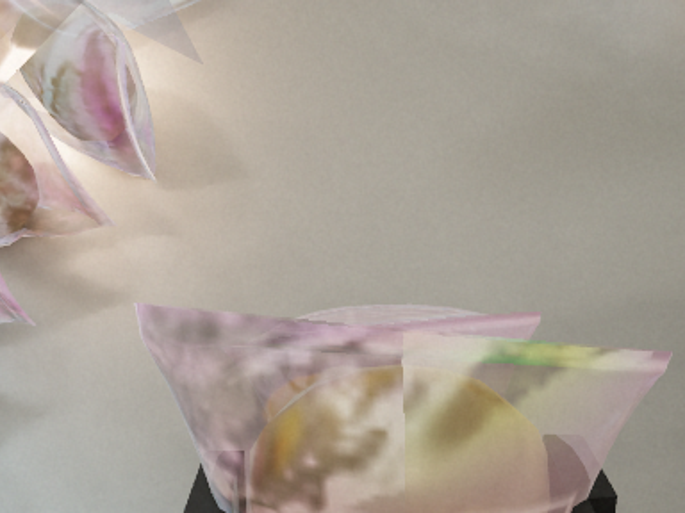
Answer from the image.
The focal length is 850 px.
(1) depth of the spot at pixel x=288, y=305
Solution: Approx. 11.3 inches.
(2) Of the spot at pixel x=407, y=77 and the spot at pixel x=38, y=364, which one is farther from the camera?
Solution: The spot at pixel x=407, y=77.
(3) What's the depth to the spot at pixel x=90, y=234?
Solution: Approx. 12.1 inches.
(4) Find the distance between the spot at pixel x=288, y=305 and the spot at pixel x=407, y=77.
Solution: Approx. 4.6 inches.
